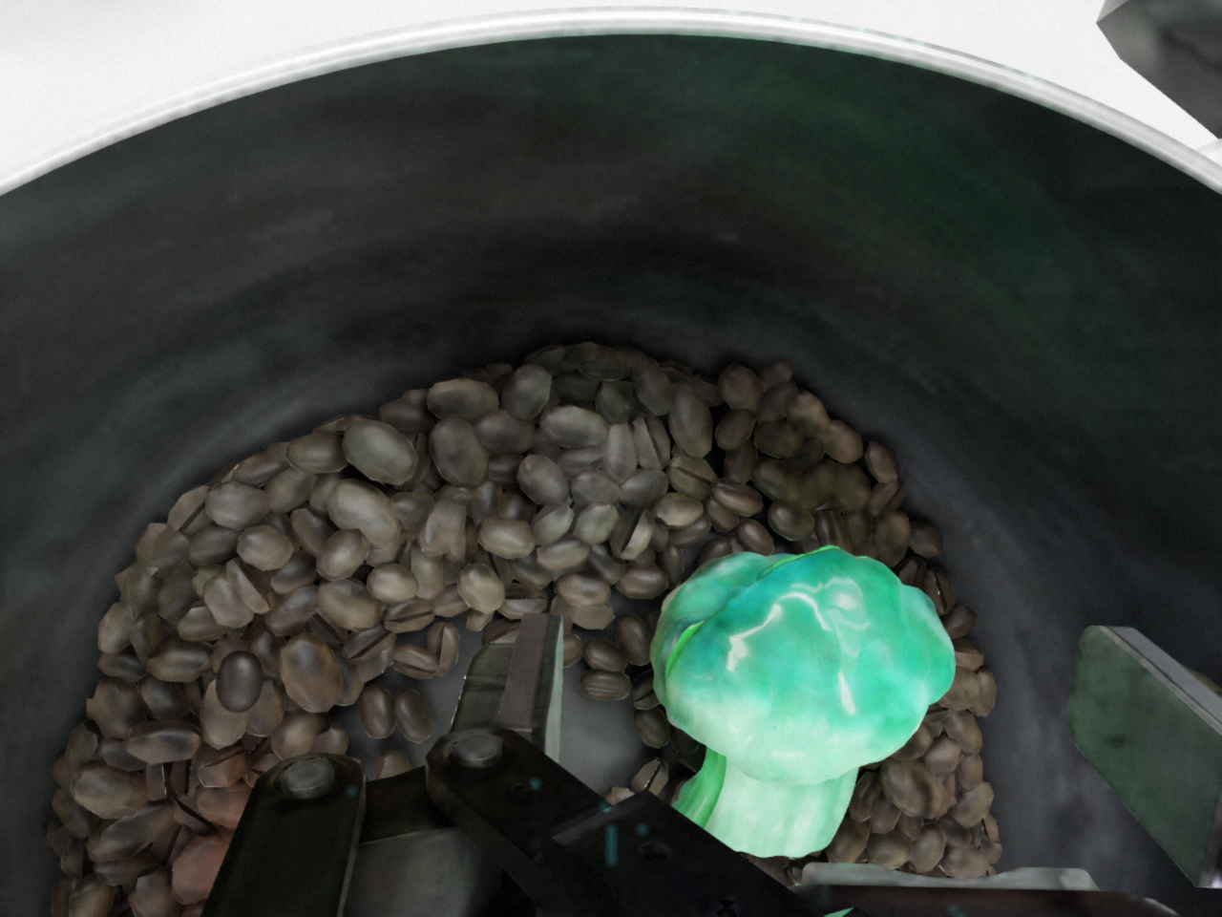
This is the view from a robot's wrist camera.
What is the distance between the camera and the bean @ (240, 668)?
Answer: About 16 cm
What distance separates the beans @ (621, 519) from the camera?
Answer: About 18 cm
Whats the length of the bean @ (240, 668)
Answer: About 1 cm
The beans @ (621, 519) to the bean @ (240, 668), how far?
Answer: About 7 cm
